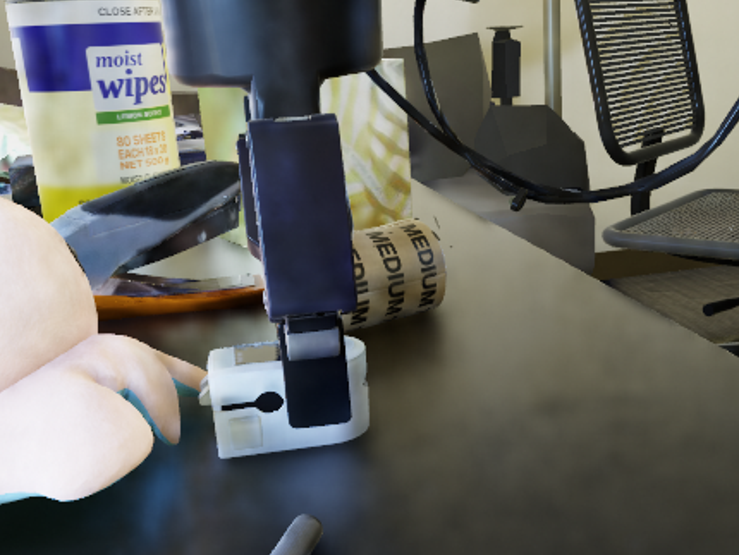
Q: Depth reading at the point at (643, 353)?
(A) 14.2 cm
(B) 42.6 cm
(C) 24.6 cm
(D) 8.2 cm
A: (B) 42.6 cm
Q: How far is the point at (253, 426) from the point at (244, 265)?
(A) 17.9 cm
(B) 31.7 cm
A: (B) 31.7 cm
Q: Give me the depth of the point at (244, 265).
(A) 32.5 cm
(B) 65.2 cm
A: (B) 65.2 cm
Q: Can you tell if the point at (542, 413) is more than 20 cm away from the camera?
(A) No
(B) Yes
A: (B) Yes
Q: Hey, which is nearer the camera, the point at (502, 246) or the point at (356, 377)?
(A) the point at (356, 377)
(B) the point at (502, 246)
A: (A) the point at (356, 377)
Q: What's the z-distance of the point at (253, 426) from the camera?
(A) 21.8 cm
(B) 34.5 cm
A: (B) 34.5 cm
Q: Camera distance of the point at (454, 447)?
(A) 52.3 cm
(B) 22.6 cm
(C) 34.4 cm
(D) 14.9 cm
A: (C) 34.4 cm
